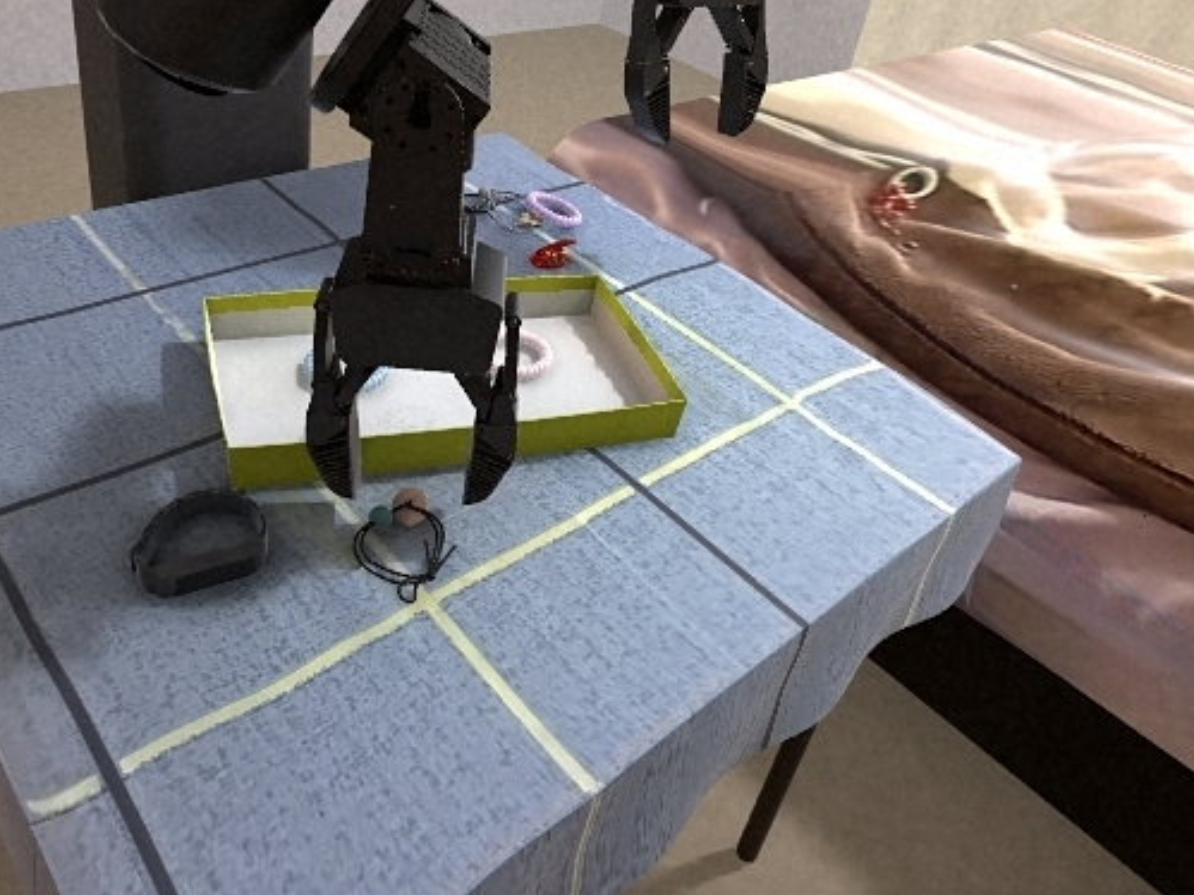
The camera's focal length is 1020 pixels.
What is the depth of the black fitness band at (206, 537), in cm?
49.5
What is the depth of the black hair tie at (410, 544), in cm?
58.4
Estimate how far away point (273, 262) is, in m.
0.788
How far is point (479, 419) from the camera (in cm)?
53.5
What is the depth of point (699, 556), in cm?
59.1
